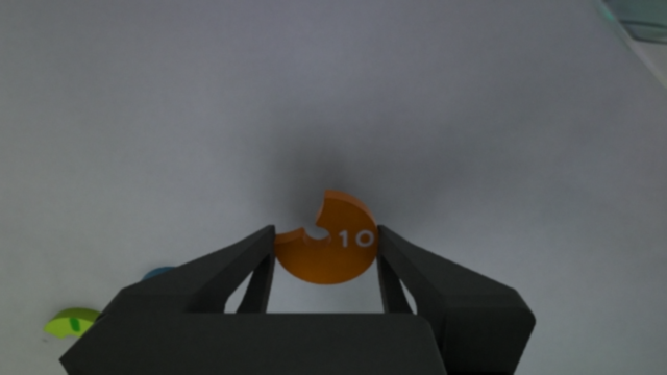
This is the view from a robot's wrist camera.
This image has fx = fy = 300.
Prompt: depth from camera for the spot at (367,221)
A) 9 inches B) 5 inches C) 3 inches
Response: B) 5 inches

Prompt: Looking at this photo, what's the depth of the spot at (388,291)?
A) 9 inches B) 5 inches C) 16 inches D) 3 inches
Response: B) 5 inches

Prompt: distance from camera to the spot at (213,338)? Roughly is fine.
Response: 2 inches.

